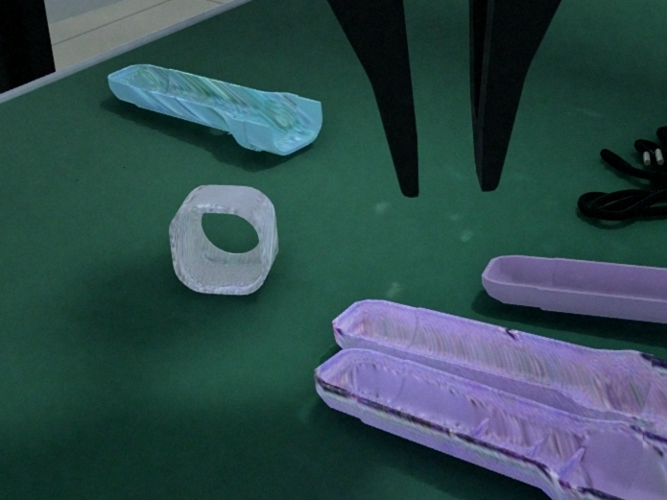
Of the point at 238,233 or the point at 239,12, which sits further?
the point at 239,12

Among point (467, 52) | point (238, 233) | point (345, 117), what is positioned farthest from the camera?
point (467, 52)

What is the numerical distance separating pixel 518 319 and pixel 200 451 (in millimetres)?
94

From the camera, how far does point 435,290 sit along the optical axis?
394 millimetres

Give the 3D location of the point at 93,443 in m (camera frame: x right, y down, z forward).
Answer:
(-0.057, 0.046, 0.342)

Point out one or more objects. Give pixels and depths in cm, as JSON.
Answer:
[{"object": "purple shell", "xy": [596, 482], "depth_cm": 31.4}, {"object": "blue shell", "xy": [264, 119], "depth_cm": 48.9}]

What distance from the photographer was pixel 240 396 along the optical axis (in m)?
0.355

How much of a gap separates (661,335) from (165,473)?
13.0 centimetres

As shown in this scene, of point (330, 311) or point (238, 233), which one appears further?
point (238, 233)

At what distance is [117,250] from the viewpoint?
16.70 inches

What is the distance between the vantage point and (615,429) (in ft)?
1.033

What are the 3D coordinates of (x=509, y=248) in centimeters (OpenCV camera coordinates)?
(5.0, -0.1, 41.1)

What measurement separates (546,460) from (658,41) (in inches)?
10.41

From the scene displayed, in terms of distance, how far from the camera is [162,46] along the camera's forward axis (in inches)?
22.41

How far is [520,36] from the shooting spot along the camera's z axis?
28.2 centimetres

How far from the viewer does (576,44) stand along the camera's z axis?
0.544 meters

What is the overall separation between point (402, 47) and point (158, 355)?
12.7 cm

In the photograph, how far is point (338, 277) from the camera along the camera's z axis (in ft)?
1.321
